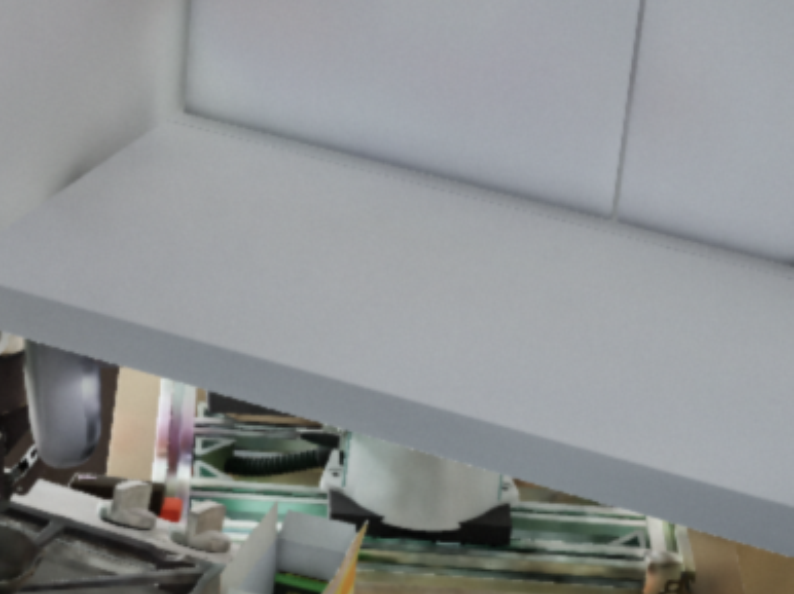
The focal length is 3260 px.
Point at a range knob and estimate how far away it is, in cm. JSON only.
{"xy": [206, 523], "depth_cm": 270.5}
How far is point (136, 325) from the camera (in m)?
1.846
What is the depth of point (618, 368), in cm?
184.1
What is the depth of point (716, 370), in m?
1.848
